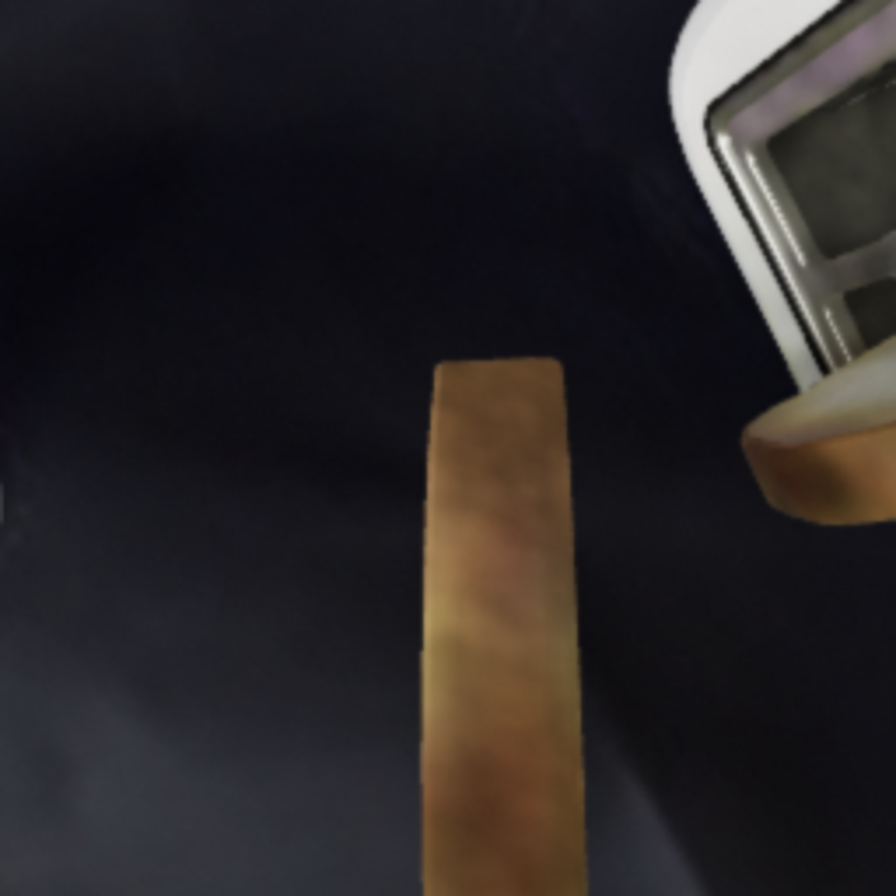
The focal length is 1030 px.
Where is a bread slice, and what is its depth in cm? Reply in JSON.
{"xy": [505, 603], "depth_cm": 11.1}
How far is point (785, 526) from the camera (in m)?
0.458
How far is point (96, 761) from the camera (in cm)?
38.5
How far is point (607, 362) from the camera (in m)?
0.460
